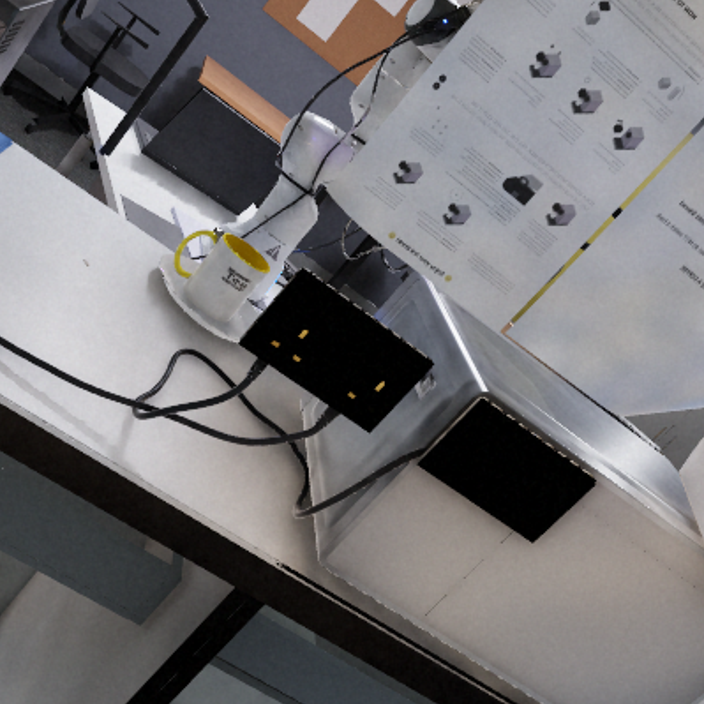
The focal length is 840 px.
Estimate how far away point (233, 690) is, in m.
1.592
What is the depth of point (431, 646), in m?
0.856
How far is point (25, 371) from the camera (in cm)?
77.2
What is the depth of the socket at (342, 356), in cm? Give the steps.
Real size ≈ 14.5 cm
Opposite edges: (269, 303), (402, 400)
Size in pixels = √((402 - 269)² + (400 - 303)²) = 165 px
Depth = focal length × real size / size in pixels = 840 × 14.5 / 165 = 73.8 cm
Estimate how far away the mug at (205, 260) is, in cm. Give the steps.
Real size ≈ 12.0 cm
Opposite edges: (181, 241), (248, 296)
Size in pixels = √((248 - 181)² + (296 - 241)²) = 87 px
Depth = focal length × real size / size in pixels = 840 × 12.0 / 87 = 115.9 cm
